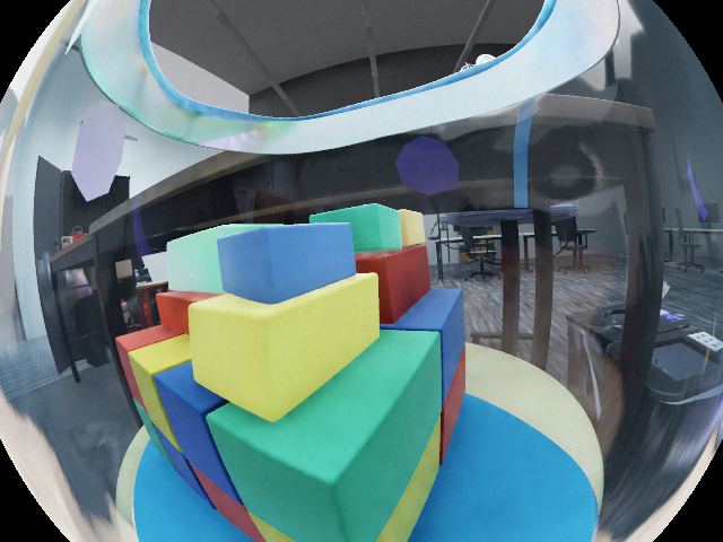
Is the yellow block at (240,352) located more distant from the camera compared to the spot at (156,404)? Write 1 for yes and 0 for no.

0

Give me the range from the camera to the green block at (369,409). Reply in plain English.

53 mm or so.

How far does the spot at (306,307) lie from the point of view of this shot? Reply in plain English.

I'd estimate 62 mm.

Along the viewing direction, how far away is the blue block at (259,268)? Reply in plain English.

Around 60 mm.

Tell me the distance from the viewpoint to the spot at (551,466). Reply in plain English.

Looks like 88 mm.

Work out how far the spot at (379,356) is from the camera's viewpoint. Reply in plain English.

Roughly 80 mm.

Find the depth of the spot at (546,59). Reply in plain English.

The spot at (546,59) sits about 93 mm away.

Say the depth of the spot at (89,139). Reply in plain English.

The spot at (89,139) sits about 79 mm away.

